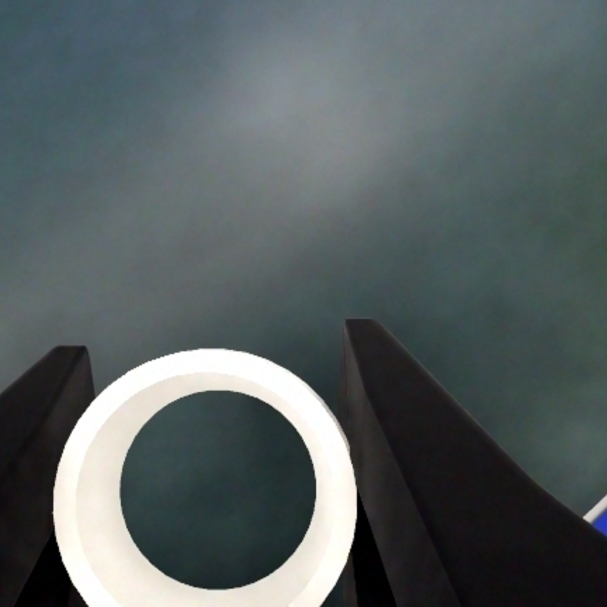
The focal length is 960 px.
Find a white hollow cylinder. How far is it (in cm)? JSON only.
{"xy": [100, 437], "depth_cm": 7.4}
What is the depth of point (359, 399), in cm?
7.1
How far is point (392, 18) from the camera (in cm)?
13.8
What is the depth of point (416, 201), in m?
0.135
